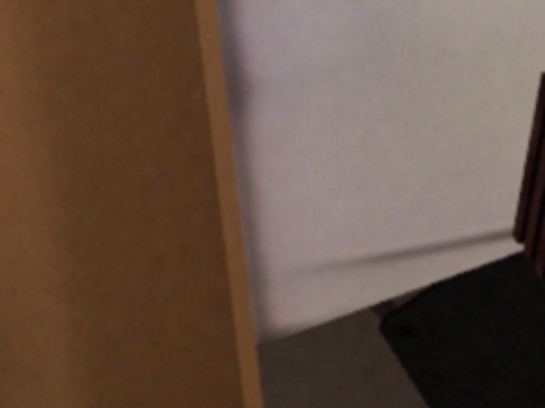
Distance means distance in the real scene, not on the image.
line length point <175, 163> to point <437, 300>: 58.4 cm
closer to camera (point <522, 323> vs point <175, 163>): point <175, 163>
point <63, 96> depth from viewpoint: 21.9 cm
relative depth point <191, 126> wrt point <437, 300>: -55.7 cm
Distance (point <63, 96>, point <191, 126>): 3.1 cm
